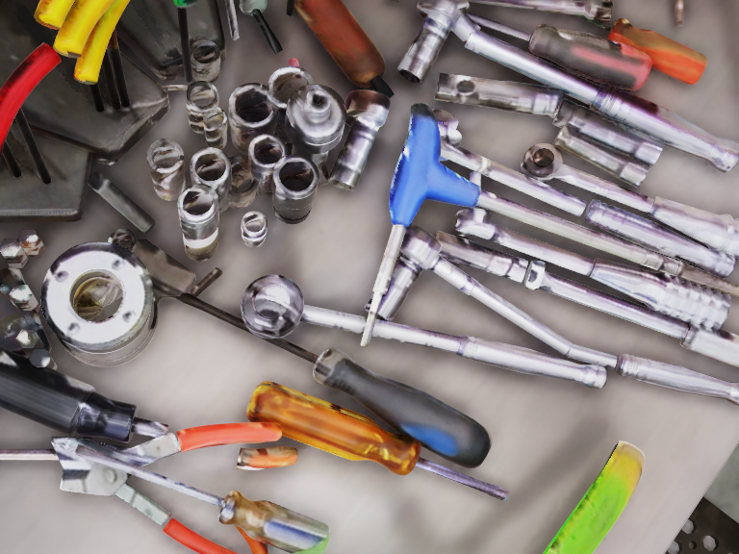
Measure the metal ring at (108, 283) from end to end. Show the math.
Physical size ≈ 8.4 cm
Edge pixels: (65, 251), (138, 354)
Size in the image = √((138 - 65)² + (354 - 251)²) = 126 px
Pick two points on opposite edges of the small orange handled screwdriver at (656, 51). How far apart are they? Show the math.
Physical size ≈ 9.8 cm
Edge pixels: (581, 15), (702, 73)
Size in the image = √((702 - 581)² + (73 - 15)²) = 134 px
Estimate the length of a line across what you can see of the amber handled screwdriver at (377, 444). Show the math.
Physical size ≈ 18.1 cm
Edge pixels: (250, 398), (508, 493)
Size in the image = √((508 - 250)² + (493 - 398)²) = 275 px
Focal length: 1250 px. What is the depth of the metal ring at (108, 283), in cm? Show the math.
Distance = focal length · physical size / size in the image = 1250 · 8.4 / 126 = 83.3 cm
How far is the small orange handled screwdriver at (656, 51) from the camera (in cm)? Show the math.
Distance = focal length · physical size / size in the image = 1250 · 9.8 / 134 = 91.4 cm
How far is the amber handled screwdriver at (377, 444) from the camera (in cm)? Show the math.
Distance = focal length · physical size / size in the image = 1250 · 18.1 / 275 = 82.3 cm
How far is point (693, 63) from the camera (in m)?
0.902
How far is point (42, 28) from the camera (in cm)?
85.3
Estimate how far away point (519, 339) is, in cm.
85.8
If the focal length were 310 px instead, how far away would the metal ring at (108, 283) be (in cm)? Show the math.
Distance = focal length · physical size / size in the image = 310 · 8.4 / 126 = 20.7 cm
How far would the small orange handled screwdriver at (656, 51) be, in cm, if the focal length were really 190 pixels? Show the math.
Distance = focal length · physical size / size in the image = 190 · 9.8 / 134 = 13.9 cm
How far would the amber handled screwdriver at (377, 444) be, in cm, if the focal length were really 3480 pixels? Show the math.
Distance = focal length · physical size / size in the image = 3480 · 18.1 / 275 = 229.0 cm
